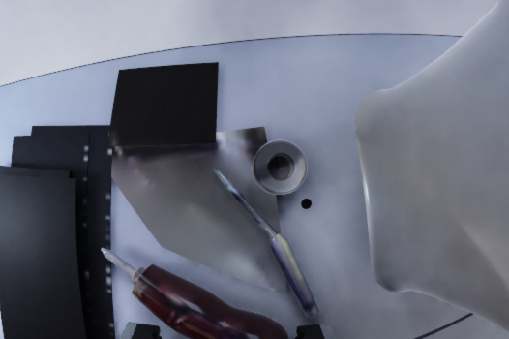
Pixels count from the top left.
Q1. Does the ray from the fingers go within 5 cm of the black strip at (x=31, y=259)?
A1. no

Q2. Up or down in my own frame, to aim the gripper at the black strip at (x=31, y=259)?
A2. In gripper coordinates, pointing straight at the black strip at (x=31, y=259) requires the gripper to move up.

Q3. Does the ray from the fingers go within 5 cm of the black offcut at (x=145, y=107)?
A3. no

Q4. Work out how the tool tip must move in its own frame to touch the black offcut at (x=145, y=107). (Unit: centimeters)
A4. In the gripper's own frame, the offset from the fingertips to the black offcut at (x=145, y=107) is 4.2 cm left, 10.3 cm up and 4.5 cm forward.

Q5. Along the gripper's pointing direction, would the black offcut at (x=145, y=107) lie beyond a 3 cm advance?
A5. yes

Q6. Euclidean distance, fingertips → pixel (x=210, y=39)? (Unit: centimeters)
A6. The distance separating pixel (x=210, y=39) from the fingertips is 15.2 cm.

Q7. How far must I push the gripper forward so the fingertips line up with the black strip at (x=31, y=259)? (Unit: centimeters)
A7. Counting only the direction the gripper points, the black strip at (x=31, y=259) is ahead of the jaw tips by 1.2 cm.

